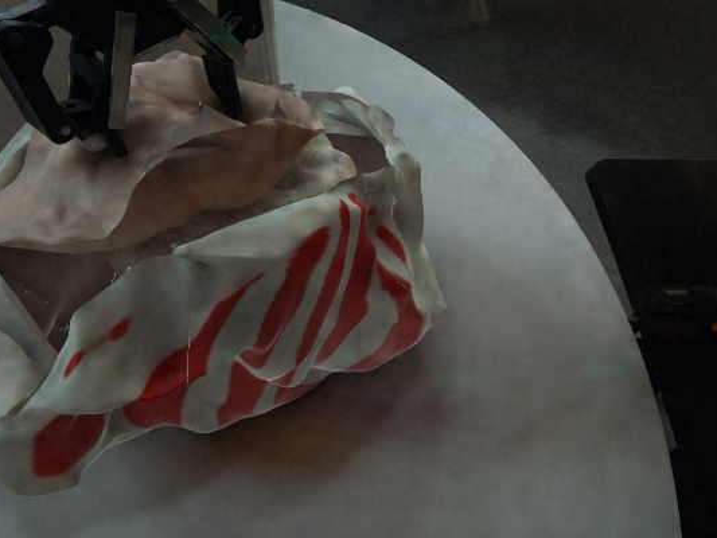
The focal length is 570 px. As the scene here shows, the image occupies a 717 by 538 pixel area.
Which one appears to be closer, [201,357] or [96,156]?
[201,357]

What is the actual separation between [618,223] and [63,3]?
17.42 inches

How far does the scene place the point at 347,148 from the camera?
48.1 centimetres

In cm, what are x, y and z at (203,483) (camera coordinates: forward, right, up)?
(35.2, -9.6, -13.3)

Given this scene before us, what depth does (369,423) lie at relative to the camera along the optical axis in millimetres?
380

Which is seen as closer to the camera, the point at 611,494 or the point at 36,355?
the point at 36,355

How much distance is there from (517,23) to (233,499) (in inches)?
79.31

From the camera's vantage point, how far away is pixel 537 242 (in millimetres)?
477

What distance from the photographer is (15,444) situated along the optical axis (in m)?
0.258

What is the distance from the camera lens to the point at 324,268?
270 mm

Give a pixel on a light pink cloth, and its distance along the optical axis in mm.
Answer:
[168,180], 272 mm

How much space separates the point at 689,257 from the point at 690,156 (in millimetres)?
1386

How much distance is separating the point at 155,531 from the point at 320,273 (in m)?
0.194

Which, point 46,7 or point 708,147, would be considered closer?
point 46,7

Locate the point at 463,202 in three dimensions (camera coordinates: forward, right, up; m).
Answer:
(0.498, 0.092, 0.058)

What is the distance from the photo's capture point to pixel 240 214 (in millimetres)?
360

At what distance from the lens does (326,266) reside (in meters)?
0.271

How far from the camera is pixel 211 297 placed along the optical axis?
237 millimetres
